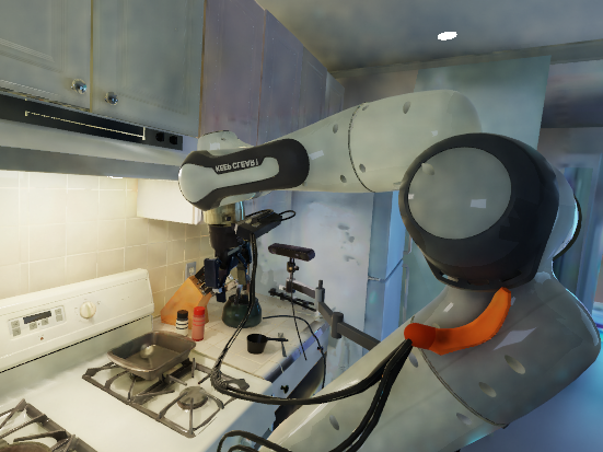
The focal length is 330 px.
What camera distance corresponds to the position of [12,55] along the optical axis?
566mm

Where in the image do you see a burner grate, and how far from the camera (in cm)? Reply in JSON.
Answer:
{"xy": [138, 403], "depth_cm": 84.8}

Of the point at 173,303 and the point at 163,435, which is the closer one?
the point at 163,435

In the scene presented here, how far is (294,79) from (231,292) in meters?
1.200

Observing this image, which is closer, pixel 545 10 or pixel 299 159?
pixel 299 159

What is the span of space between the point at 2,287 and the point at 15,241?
0.134 m

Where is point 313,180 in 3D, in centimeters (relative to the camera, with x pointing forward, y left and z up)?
(40.9, -1.1, 5.7)

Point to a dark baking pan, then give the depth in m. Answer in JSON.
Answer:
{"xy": [172, 346], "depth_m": 1.099}

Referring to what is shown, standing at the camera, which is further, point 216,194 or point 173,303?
point 173,303

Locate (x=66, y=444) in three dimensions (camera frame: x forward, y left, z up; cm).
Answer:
(68.2, 53.6, -49.6)

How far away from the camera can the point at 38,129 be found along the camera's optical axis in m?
0.609

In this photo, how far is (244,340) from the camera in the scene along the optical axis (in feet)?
4.145

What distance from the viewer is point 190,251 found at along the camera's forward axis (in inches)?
60.82

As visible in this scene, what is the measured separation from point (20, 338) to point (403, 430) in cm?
97.5

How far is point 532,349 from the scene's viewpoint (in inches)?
10.44

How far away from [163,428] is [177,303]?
57.7 cm

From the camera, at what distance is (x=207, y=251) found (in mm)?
1661

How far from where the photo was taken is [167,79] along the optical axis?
92.0cm

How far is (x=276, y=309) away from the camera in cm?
165.1
